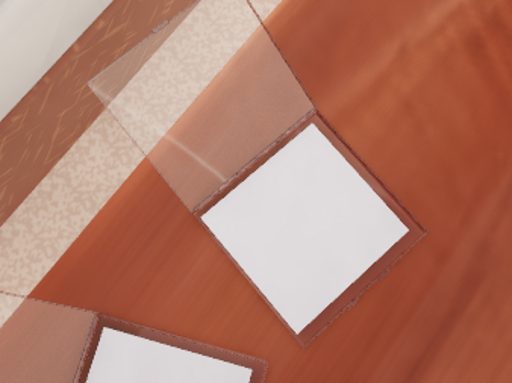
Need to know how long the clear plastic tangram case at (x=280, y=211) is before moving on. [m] 0.224 m, roughly.
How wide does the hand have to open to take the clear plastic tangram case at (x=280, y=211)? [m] 0.116 m or so.
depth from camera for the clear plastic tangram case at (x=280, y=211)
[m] Depth: 0.439 m.
